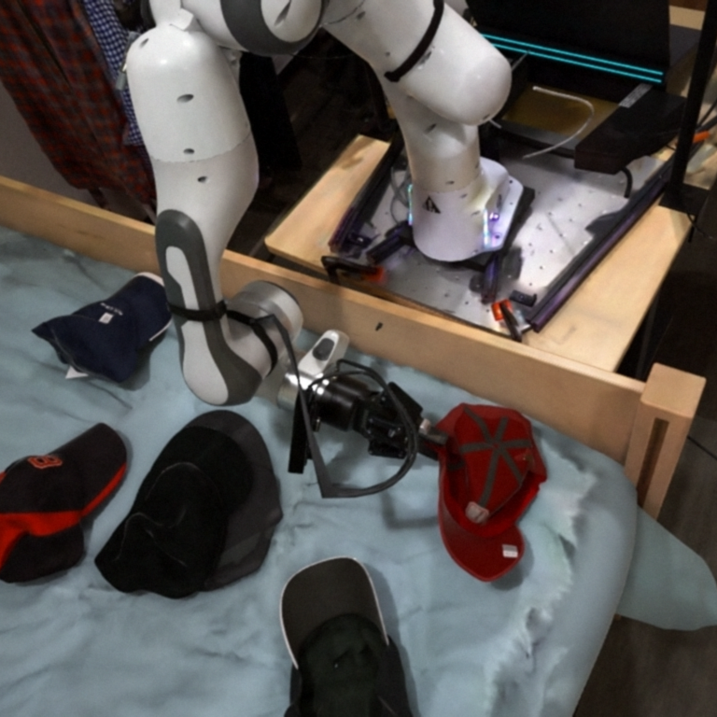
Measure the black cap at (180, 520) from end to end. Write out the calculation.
Physical span ≈ 25.6 cm
Edges: (137, 590), (232, 437)
Span in the image = √((232 − 137)² + (590 − 437)²) = 180 px
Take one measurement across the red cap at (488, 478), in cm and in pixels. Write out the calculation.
Physical span ≈ 22.9 cm
Edges: (475, 404), (506, 572)
Span in the image = √((506 − 475)² + (572 − 404)²) = 171 px
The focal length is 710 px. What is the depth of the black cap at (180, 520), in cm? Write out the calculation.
Depth = focal length × physical span / span in the image = 710 × 25.6 / 180 = 101.0 cm
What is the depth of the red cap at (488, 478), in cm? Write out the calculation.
Depth = focal length × physical span / span in the image = 710 × 22.9 / 171 = 95.1 cm
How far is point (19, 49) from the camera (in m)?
1.537
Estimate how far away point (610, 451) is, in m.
1.062
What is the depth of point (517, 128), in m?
1.417
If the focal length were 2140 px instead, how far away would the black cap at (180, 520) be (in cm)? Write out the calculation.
Depth = focal length × physical span / span in the image = 2140 × 25.6 / 180 = 304.4 cm
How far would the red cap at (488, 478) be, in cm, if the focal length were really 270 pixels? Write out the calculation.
Depth = focal length × physical span / span in the image = 270 × 22.9 / 171 = 36.2 cm
